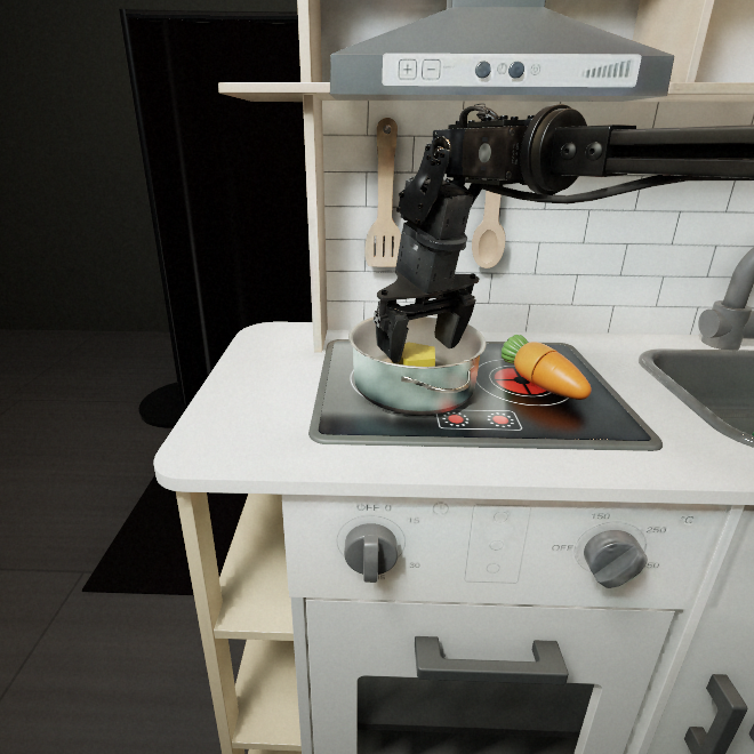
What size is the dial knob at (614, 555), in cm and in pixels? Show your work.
Actual size: about 4.0 cm
Opposite edges: (590, 570), (638, 542)
Size in pixels = sqrt((638 - 590)^2 + (570 - 542)^2) = 56 px
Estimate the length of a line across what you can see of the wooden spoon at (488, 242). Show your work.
Actual size: about 7.3 cm
Opposite edges: (481, 267), (500, 202)
Size in pixels = sqrt((500 - 481)^2 + (267 - 202)^2) = 68 px
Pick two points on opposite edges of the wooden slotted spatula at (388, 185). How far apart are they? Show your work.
Actual size: about 15.1 cm
Opposite edges: (380, 267), (395, 121)
Size in pixels = sqrt((395 - 380)^2 + (267 - 121)^2) = 147 px
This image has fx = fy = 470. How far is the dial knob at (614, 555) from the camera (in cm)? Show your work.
Distance = focal length * actual size / size in pixels = 470 * 4.0 / 56 = 33.6 cm
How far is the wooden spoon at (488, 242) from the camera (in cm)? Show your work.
Distance = focal length * actual size / size in pixels = 470 * 7.3 / 68 = 50.5 cm
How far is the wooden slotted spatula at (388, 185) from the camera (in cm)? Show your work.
Distance = focal length * actual size / size in pixels = 470 * 15.1 / 147 = 48.3 cm
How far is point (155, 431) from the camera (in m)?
1.317
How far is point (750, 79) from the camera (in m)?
0.470
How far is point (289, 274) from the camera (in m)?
1.348
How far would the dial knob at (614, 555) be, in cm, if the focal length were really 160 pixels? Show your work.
Distance = focal length * actual size / size in pixels = 160 * 4.0 / 56 = 11.4 cm
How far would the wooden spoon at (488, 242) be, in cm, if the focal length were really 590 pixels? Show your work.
Distance = focal length * actual size / size in pixels = 590 * 7.3 / 68 = 63.3 cm
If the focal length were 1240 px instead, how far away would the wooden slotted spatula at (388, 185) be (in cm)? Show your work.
Distance = focal length * actual size / size in pixels = 1240 * 15.1 / 147 = 127.4 cm
